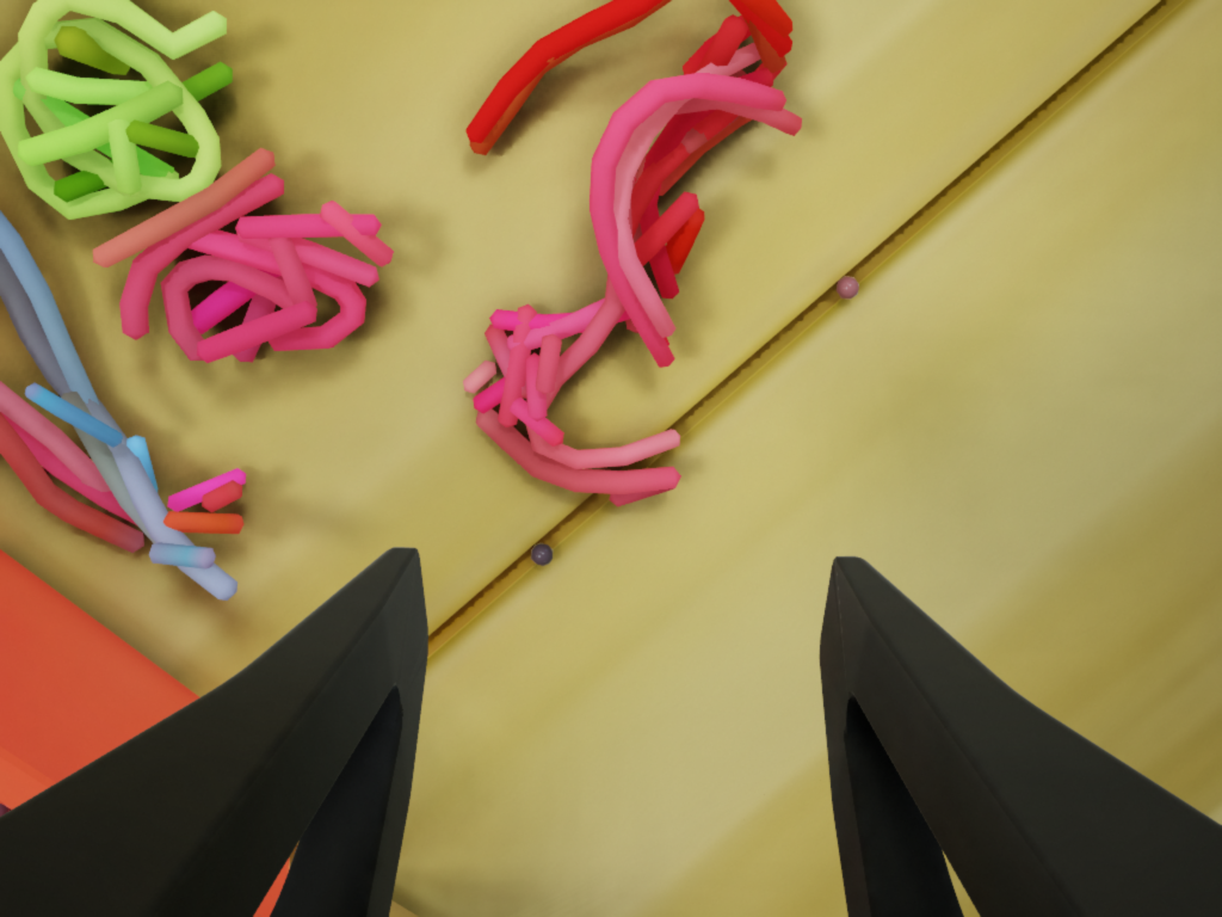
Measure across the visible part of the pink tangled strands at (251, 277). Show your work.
Real span ≈ 3.7 cm
Opposite edges: (199, 191), (295, 349)
Span in pixels = sqrt((295 - 199)^2 + (349 - 191)^2) = 185 px
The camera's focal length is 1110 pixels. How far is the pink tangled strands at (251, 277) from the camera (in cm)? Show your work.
Distance = focal length * real span / span in pixels = 1110 * 3.7 / 185 = 22.2 cm
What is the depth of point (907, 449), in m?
0.297
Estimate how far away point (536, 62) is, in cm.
22.1
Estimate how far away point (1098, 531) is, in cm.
32.6
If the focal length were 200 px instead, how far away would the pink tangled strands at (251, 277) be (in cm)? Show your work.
Distance = focal length * real span / span in pixels = 200 * 3.7 / 185 = 4.0 cm
